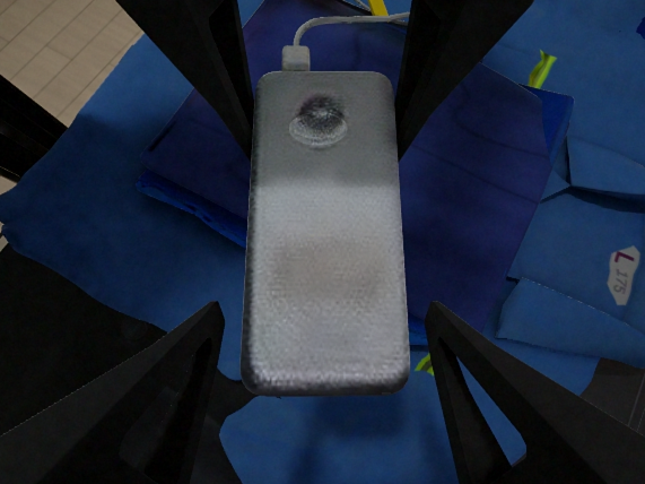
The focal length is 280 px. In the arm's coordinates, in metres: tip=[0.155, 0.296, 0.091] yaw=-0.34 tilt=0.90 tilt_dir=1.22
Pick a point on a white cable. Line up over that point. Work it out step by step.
White cable: pixel (299, 61)
Spot straight below the gripper: (324, 313)
Gap right in the image ≈ -0.013 m
Gap up in the image ≈ 0.131 m
Image right, in the arm's axes = (cos(yaw), sin(yaw)) = (cos(-0.34), sin(-0.34)) = (0.943, -0.333)
Image up, in the arm's axes = (-sin(yaw), cos(yaw)) = (0.333, 0.943)
Move = gap right × image right + gap up × image up = -0.013 × (0.943, -0.333) + 0.131 × (0.333, 0.943) = (0.031, 0.128) m
Goal = tip + move = (0.155, 0.296) + (0.031, 0.128) = (0.186, 0.424) m
Distance to move = √(0.031² + 0.128²) = 0.132 m
Already lined up (within 0.02 m)? 0.132 ≥ 0.02, so no
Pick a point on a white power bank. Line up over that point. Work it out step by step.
White power bank: pixel (349, 207)
Spot straight below the gripper: (324, 313)
Gap right in the image ≈ 0.011 m
Gap up in the image ≈ 0.045 m
Image right, in the arm's axes = (cos(yaw), sin(yaw)) = (cos(-0.34), sin(-0.34)) = (0.943, -0.333)
Image up, in the arm's axes = (-sin(yaw), cos(yaw)) = (0.333, 0.943)
Move = gap right × image right + gap up × image up = 0.011 × (0.943, -0.333) + 0.045 × (0.333, 0.943) = (0.025, 0.039) m
Goal = tip + move = (0.155, 0.296) + (0.025, 0.039) = (0.180, 0.335) m
Distance to move = √(0.025² + 0.039²) = 0.046 m
Already lined up (within 0.02 m)? 0.046 ≥ 0.02, so no
